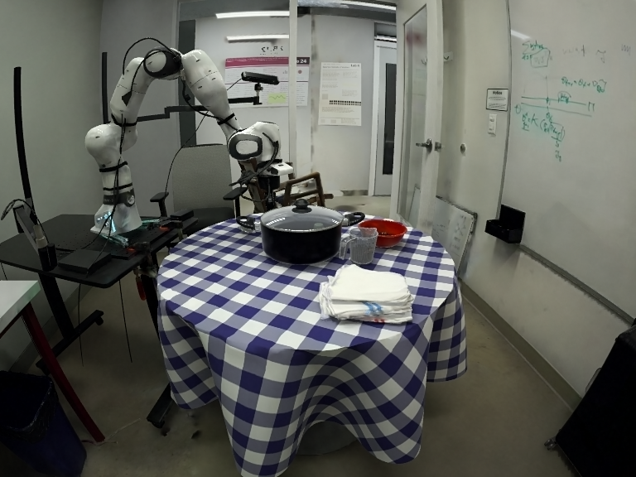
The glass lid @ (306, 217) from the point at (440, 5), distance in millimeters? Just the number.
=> 1735
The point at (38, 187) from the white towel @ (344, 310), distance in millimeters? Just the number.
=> 2057
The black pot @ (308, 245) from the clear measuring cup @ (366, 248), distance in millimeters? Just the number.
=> 160
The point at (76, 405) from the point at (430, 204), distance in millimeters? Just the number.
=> 2183
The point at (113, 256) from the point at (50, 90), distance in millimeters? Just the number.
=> 1657
